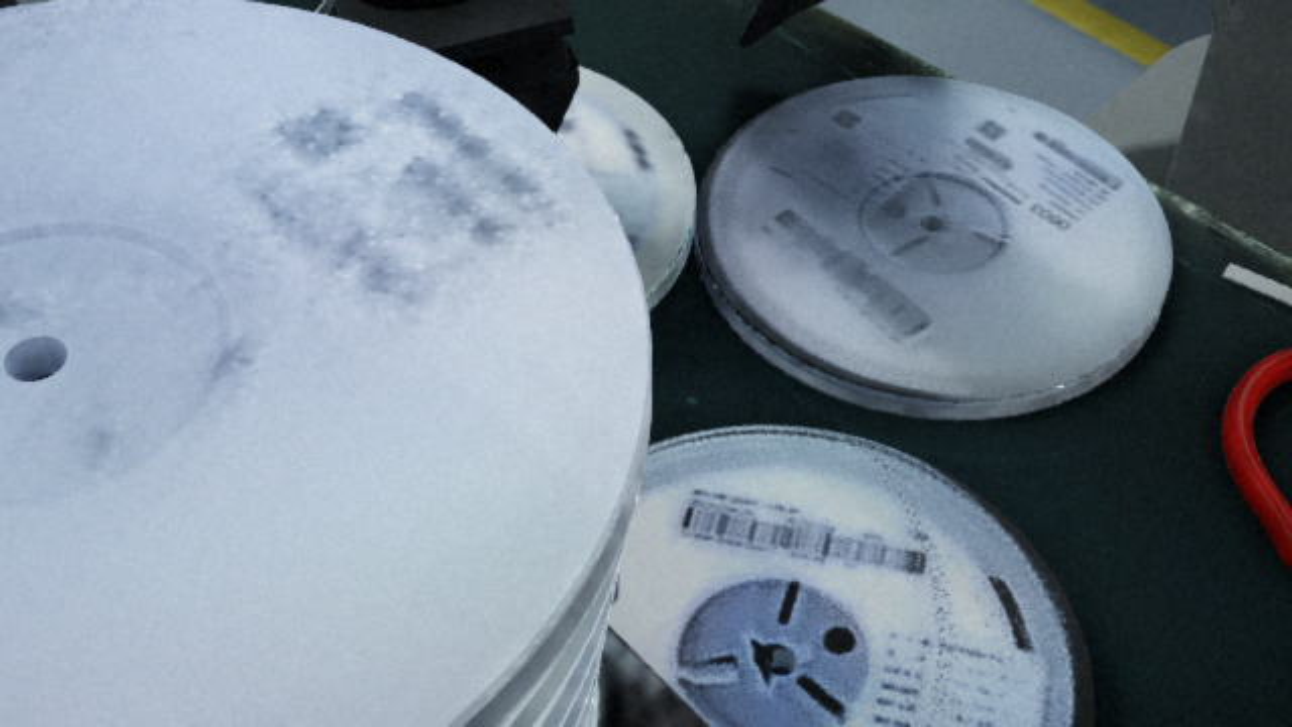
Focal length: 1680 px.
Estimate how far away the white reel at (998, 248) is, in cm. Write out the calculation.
True size: about 17.7 cm
Edge pixels: (694, 248), (1172, 248)
Size in pixels = 1172 - 694 = 478 px
Depth = focal length * true size / size in pixels = 1680 * 17.7 / 478 = 62.2 cm
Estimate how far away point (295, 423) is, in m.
0.23
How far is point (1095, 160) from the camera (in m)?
0.65
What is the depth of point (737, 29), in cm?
73.0
